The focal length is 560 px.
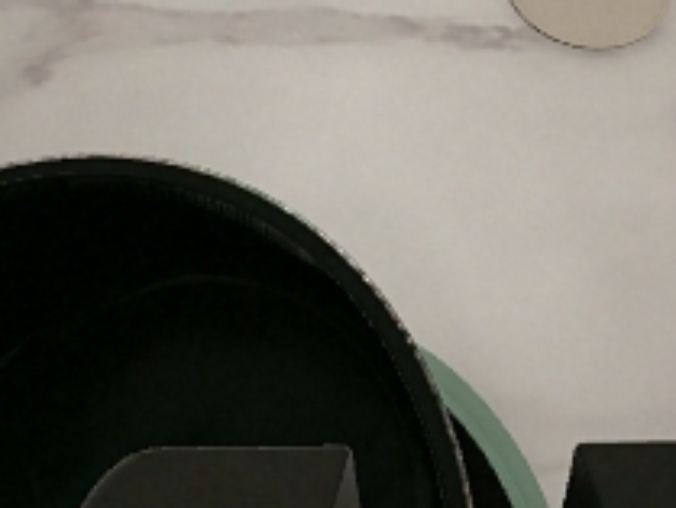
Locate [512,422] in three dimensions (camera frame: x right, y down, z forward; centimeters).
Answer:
(9.6, 8.7, 29.0)

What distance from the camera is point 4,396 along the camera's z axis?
23.5cm

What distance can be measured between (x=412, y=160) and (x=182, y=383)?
18.7 cm

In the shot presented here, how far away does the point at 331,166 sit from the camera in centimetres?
34.6

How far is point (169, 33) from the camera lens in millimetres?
390

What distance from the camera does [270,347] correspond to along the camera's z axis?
0.21 metres

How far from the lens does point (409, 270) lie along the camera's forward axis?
1.054ft

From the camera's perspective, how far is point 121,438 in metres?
0.22

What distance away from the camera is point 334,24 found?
1.230 ft

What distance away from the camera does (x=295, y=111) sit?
361 mm

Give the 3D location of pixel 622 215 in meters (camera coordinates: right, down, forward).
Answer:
(0.175, -0.025, 0.308)

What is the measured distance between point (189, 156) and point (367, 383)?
0.22 m

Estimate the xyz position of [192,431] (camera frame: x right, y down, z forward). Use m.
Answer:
(-0.044, 0.059, 0.215)

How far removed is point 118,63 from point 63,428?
0.25 metres

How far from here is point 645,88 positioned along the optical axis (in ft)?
1.07

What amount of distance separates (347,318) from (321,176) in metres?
0.16
